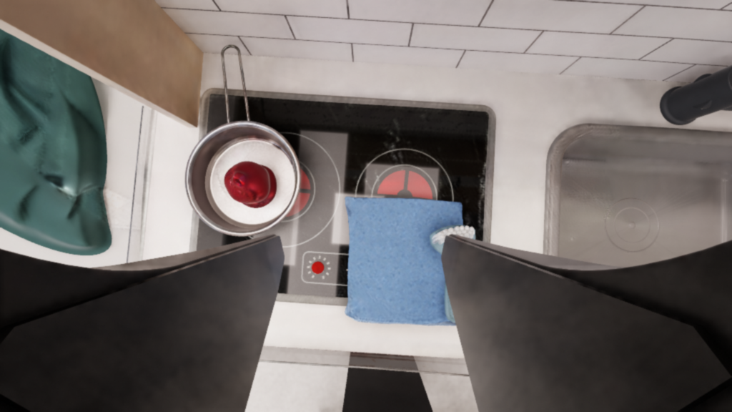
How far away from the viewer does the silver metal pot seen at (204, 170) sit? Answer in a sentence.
In camera coordinates, the silver metal pot seen at (204, 170) has a depth of 34.1 centimetres.
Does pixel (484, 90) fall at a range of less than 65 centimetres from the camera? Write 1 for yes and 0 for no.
1
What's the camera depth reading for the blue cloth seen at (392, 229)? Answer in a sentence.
The camera sees the blue cloth seen at (392, 229) at a depth of 34.2 centimetres.
